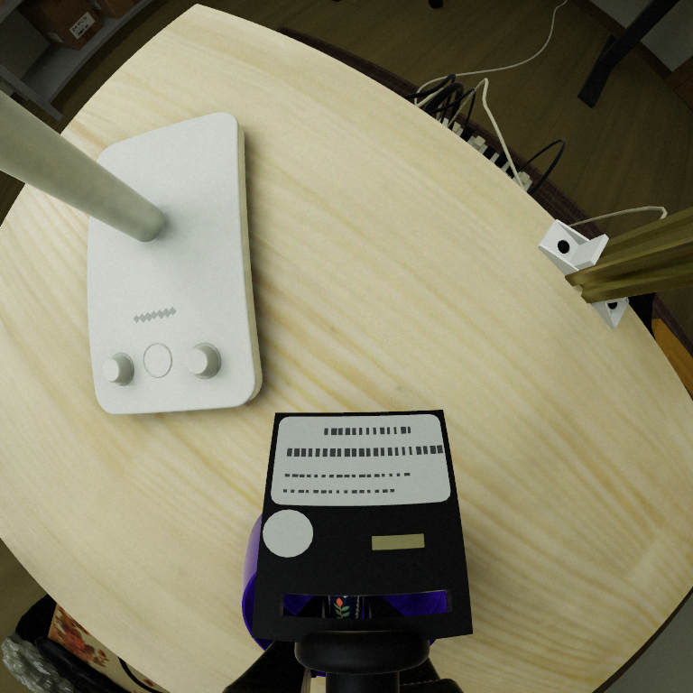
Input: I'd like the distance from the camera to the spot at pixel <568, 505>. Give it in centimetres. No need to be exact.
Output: About 15 cm from the camera.
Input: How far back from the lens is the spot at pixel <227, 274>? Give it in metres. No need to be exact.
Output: Approximately 0.13 m.
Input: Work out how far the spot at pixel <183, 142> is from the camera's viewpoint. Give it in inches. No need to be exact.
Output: About 5 in.
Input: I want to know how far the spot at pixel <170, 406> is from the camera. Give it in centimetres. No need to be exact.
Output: I'd say 13 cm.
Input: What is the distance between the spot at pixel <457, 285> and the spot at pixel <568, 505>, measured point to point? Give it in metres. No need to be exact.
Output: ~0.13 m
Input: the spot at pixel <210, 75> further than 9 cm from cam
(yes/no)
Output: yes
